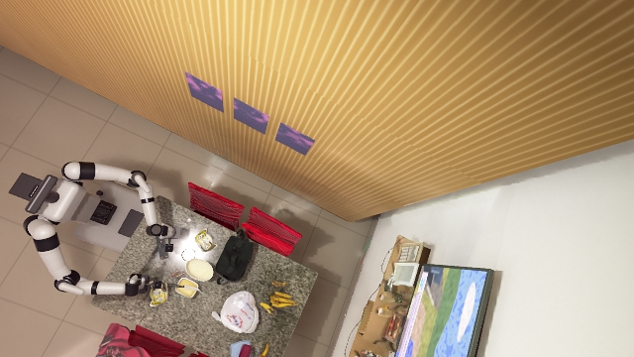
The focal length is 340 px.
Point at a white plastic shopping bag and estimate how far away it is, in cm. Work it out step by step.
Location: (243, 307)
Edge pixels: (226, 299), (254, 329)
Size in the image = sqrt((254 - 226)**2 + (329 - 299)**2) = 41 px
True size ~ 25.3 cm
Distance = focal length * true size / size in the image = 340 * 25.3 / 41 = 209.8 cm
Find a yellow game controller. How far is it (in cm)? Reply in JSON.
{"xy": [200, 238], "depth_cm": 216.7}
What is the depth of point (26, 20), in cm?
204.5
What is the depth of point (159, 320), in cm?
206.1
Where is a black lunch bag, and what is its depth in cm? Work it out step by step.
Location: (236, 265)
Edge pixels: (221, 253), (248, 265)
Size in the image = sqrt((248 - 221)**2 + (265 - 253)**2) = 30 px
True size ~ 18.4 cm
Distance = focal length * true size / size in the image = 340 * 18.4 / 30 = 208.5 cm
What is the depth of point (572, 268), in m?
1.199
